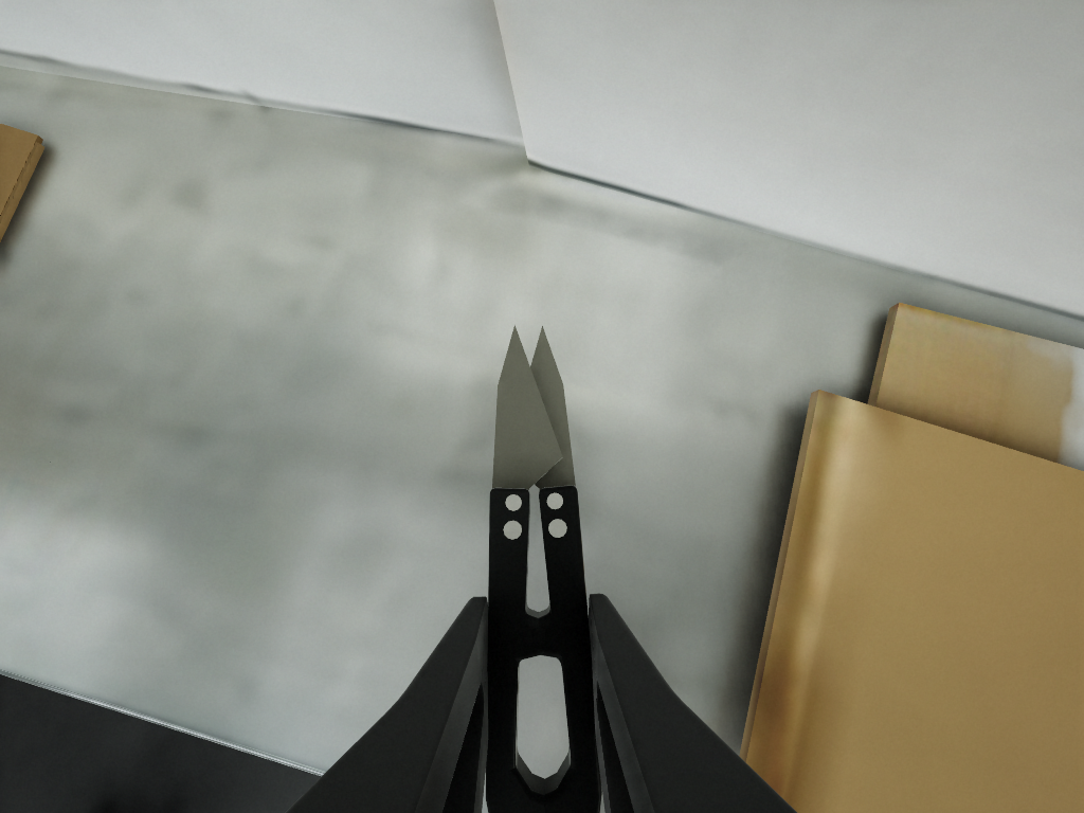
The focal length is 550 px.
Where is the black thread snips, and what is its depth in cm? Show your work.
Location: (537, 436)
Edge pixels: (489, 568), (584, 568)
Size in the image = 584 - 489 = 95 px
Physical size: about 1.8 cm
Depth = focal length * physical size / size in the image = 550 * 1.8 / 95 = 10.4 cm
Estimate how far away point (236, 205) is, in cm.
19.7
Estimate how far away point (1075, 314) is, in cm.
17.8
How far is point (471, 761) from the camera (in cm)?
8.8
